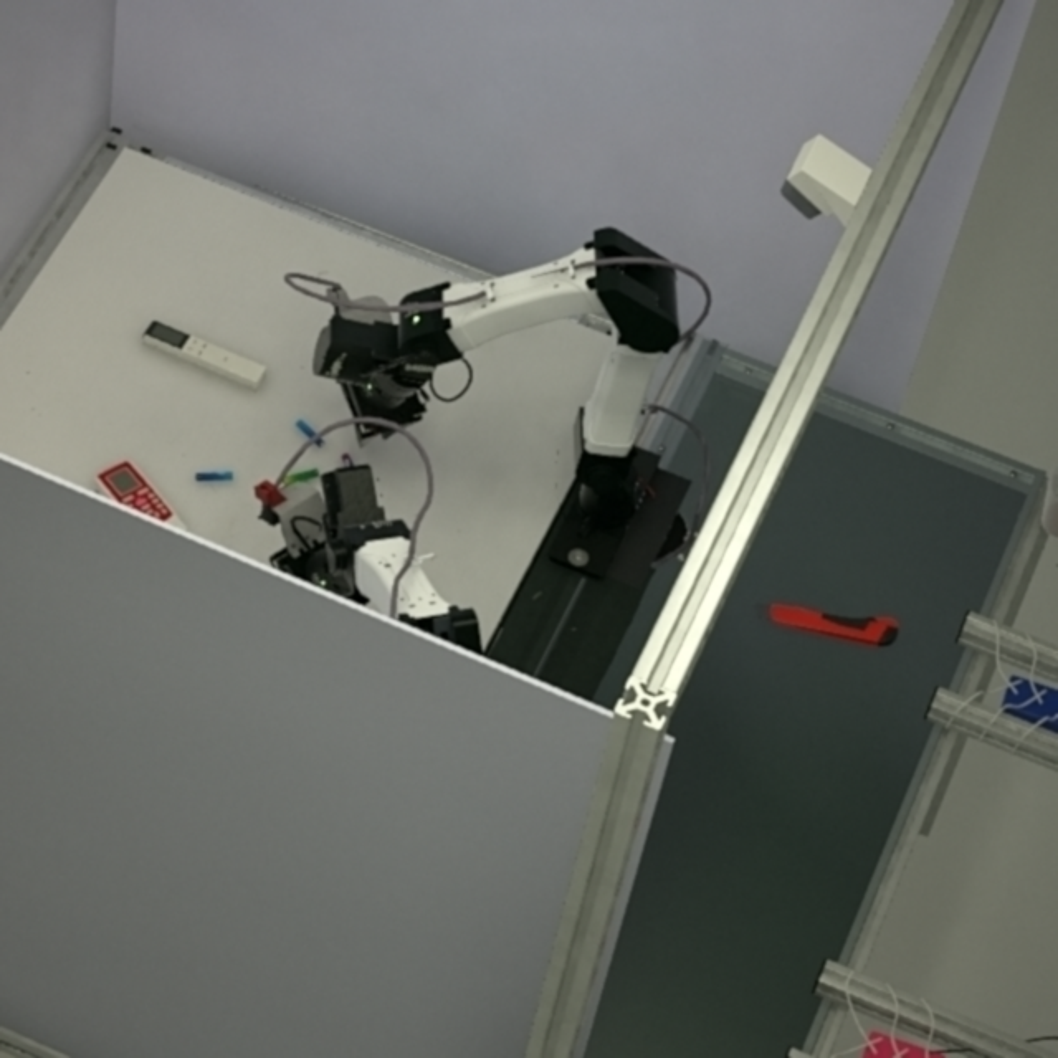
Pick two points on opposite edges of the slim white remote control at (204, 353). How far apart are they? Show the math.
Real size ≈ 15.4 cm
Endpoints: (145, 330), (264, 376)
Size in pixels = sqrt((264 - 145)^2 + (376 - 330)^2) = 128 px
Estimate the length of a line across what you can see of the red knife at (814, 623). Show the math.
Real size ≈ 16.3 cm
Endpoints: (759, 616), (897, 634)
Size in pixels = sqrt((897 - 759)^2 + (634 - 616)^2) = 139 px
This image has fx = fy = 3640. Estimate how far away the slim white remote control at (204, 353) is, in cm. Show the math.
Distance from the camera = focal length * real size / size in pixels = 3640 * 15.4 / 128 = 437.9 cm
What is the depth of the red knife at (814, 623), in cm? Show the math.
Distance from the camera = focal length * real size / size in pixels = 3640 * 16.3 / 139 = 426.8 cm
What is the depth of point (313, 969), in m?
3.501
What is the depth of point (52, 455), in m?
4.261
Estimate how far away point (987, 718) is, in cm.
417.7
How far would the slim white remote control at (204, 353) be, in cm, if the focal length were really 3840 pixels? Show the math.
Distance from the camera = focal length * real size / size in pixels = 3840 * 15.4 / 128 = 462.0 cm
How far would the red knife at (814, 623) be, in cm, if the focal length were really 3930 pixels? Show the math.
Distance from the camera = focal length * real size / size in pixels = 3930 * 16.3 / 139 = 460.9 cm
